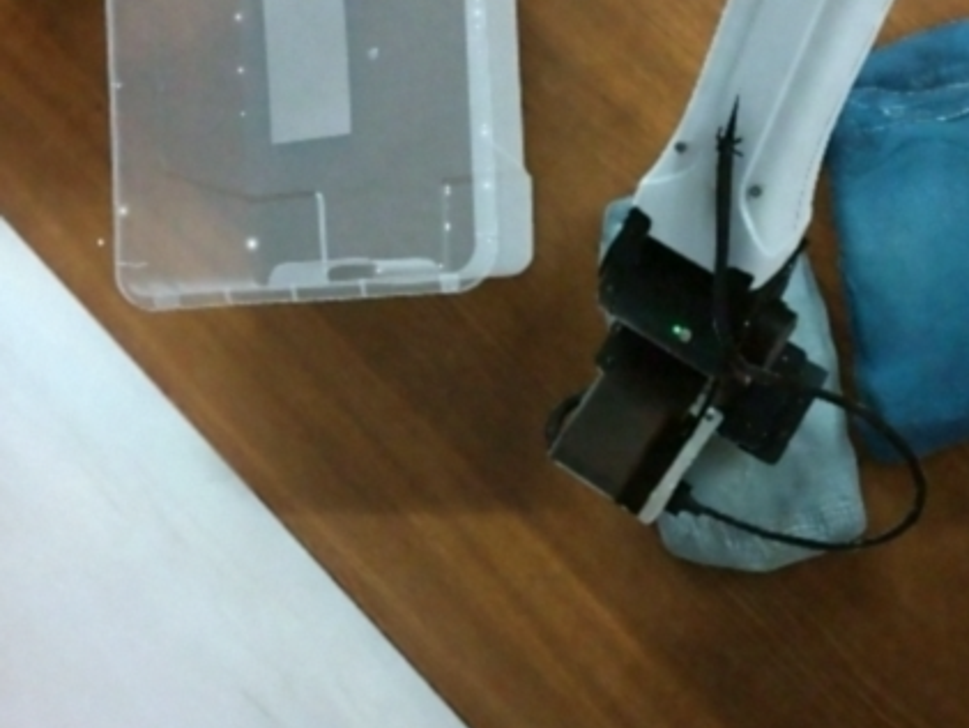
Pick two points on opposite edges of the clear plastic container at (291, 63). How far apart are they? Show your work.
Actual span ≈ 27.8 cm
Edge pixels: (108, 40), (515, 24)
Span in the image = √((515 − 108)² + (40 − 24)²) = 407 px
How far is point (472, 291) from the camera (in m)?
0.813
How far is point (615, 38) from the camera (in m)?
0.780
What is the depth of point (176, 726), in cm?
61.4
